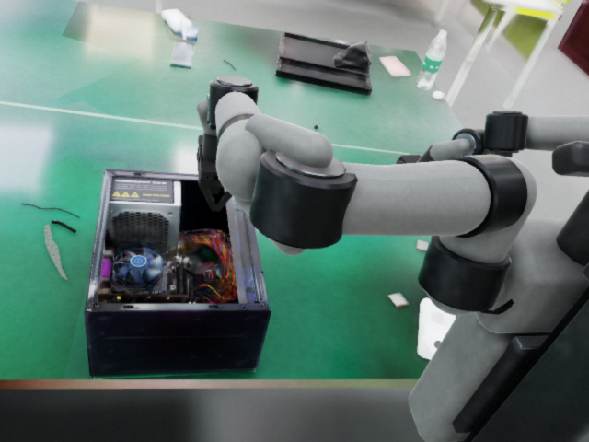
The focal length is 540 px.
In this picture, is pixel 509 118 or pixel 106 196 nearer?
pixel 509 118

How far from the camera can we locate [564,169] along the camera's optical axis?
57.9cm

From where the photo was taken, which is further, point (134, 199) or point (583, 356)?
point (134, 199)

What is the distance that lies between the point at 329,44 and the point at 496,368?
167.5cm

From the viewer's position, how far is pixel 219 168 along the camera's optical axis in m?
0.510

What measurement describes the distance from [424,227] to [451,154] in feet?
1.379

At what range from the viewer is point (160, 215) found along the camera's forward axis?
101.0 cm

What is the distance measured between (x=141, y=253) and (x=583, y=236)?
77.9 centimetres

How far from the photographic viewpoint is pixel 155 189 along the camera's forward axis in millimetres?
1019

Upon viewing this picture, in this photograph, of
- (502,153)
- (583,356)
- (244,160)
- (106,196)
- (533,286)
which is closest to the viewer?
(244,160)

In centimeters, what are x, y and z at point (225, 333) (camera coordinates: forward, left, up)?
(86.8, 11.3, -18.3)

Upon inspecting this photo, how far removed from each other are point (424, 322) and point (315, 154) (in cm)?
74.1

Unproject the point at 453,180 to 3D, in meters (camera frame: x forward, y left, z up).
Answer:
(0.520, -0.154, 0.040)

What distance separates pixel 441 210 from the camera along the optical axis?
1.673 feet

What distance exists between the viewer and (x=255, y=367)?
0.947m

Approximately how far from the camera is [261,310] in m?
0.847

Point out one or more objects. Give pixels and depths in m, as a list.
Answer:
- pink phone [398, 66]: 2.109 m
- blue cpu fan cooler [138, 264]: 0.984 m
- water bottle [434, 57]: 1.928 m
- grey flat rectangle [180, 52]: 1.846 m
- black bag [353, 52]: 2.013 m

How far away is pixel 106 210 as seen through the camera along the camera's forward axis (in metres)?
0.938
